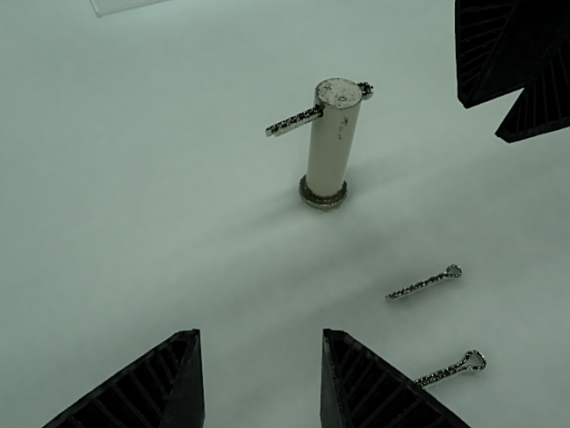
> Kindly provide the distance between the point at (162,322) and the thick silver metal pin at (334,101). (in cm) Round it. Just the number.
12
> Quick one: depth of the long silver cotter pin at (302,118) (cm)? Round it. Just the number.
15
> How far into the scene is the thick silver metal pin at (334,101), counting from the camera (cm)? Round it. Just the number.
15
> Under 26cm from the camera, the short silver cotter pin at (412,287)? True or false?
True.
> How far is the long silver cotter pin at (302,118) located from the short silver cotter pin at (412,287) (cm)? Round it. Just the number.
9
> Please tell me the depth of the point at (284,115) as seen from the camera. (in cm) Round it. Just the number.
24
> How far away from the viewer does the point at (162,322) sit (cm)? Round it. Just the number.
16
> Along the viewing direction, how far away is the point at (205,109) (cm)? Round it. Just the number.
24
